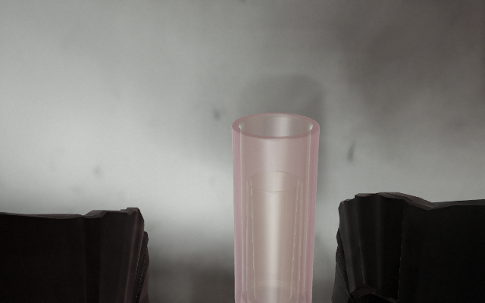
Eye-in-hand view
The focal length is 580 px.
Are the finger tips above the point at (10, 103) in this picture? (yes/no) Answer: No.
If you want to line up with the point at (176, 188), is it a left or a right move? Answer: left
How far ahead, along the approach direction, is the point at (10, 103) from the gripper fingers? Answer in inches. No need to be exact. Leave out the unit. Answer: 1
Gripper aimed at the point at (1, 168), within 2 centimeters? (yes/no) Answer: No.
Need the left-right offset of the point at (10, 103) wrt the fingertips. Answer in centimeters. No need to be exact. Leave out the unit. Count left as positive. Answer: 4
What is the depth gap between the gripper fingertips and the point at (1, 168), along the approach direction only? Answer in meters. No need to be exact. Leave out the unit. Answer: 0.03
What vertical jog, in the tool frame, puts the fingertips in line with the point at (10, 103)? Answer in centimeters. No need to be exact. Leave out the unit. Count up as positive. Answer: 2
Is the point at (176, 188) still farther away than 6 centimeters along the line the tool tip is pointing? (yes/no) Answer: No.
